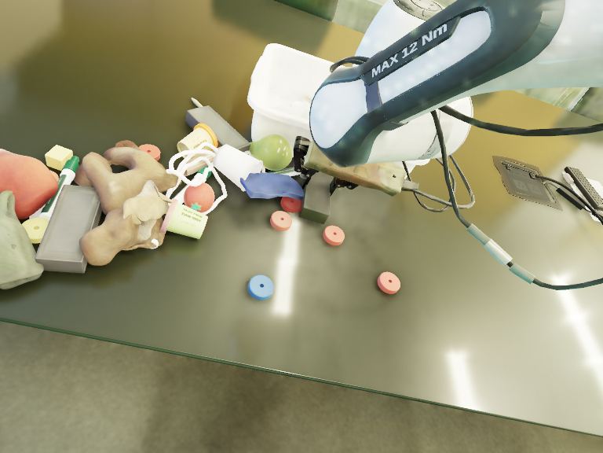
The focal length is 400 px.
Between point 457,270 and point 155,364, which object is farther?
point 155,364

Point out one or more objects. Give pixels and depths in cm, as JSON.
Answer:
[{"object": "white cup", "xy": [225, 155], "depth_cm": 63.9}, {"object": "small blue disc", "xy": [264, 284], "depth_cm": 56.0}, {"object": "white rope", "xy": [191, 152], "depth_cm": 61.0}, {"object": "brown plush toy", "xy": [140, 184], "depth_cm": 55.4}, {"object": "toy strawberry", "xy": [198, 197], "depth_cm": 58.6}]

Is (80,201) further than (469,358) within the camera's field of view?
No

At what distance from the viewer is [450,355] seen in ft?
1.94

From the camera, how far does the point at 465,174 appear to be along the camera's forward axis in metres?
0.95

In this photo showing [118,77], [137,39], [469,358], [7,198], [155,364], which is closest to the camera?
[7,198]

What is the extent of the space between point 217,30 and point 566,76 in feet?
3.20

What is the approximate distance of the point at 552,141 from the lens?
4.103 ft

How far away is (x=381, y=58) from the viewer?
13.03 inches

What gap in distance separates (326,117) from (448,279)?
17.18 inches

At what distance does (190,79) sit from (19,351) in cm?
86.8

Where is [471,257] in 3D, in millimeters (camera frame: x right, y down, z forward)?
(325, 59, 755)

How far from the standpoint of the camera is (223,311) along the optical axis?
52.6 centimetres

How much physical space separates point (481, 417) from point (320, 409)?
1.948 feet

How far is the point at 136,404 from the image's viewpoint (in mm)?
1075

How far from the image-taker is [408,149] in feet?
1.35

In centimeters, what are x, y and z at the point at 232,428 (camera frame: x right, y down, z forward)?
(-19.5, 56.5, 110.9)

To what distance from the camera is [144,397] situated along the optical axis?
1092 millimetres
